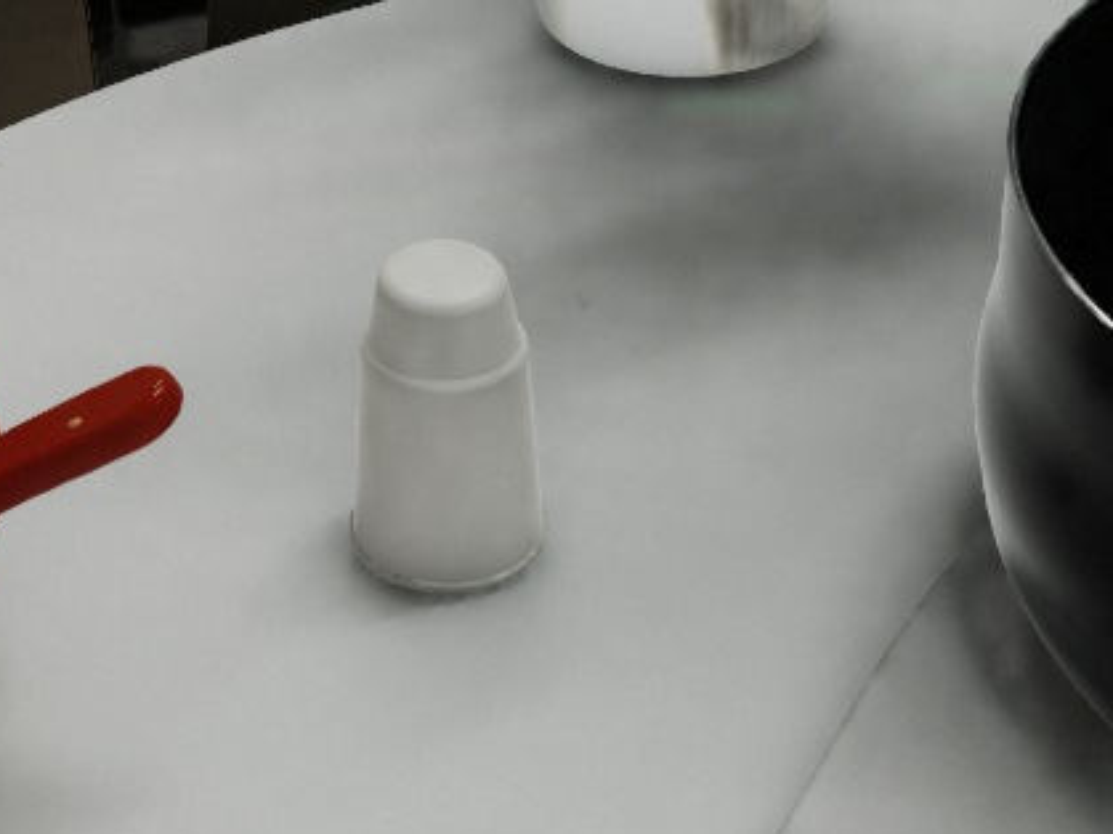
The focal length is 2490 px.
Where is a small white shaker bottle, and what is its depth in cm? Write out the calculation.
Position in the image: (442, 447)
Edge pixels: (447, 239), (447, 592)
Apparent size = 592 - 239 = 353 px
Real size ≈ 7.8 cm
Distance from the camera = focal length * real size / apparent size = 2490 * 7.8 / 353 = 55.0 cm
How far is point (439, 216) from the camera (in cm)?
67.5
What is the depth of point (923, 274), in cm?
64.5
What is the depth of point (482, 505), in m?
0.54
